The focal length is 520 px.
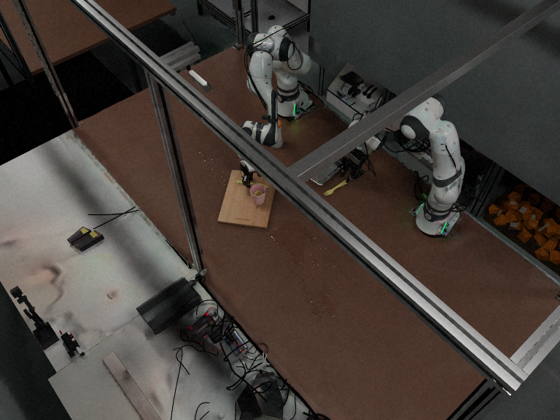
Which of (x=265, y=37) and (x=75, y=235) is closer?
(x=265, y=37)

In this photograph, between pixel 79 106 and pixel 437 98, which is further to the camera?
pixel 79 106

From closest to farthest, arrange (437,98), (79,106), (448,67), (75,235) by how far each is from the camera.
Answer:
(448,67)
(437,98)
(75,235)
(79,106)

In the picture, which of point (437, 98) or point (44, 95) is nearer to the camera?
point (437, 98)

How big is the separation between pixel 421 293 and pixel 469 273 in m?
1.471

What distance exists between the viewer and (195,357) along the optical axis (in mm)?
2113

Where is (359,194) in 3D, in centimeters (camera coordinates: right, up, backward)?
(39.8, 7.9, -259.9)

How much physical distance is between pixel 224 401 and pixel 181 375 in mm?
202

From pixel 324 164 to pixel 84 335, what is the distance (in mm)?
1485

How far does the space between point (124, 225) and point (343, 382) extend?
1264 mm

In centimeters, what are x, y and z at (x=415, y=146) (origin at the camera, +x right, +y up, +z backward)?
(95.7, 45.2, -365.6)

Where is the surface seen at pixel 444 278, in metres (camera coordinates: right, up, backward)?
(0.735, -0.308, -2.311)

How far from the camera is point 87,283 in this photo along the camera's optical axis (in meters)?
2.319

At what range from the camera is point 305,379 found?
204.3cm

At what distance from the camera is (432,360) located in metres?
2.089

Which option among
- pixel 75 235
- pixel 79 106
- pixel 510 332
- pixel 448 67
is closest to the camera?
pixel 448 67

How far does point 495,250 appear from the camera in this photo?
2.398m

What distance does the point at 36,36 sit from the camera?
2402 millimetres

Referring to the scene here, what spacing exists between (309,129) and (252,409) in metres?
1.536

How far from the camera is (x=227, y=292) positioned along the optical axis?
2.273 m

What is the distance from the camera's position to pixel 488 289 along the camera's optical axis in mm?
2277

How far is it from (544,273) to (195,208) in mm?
1654

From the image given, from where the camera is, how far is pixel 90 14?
5.025ft
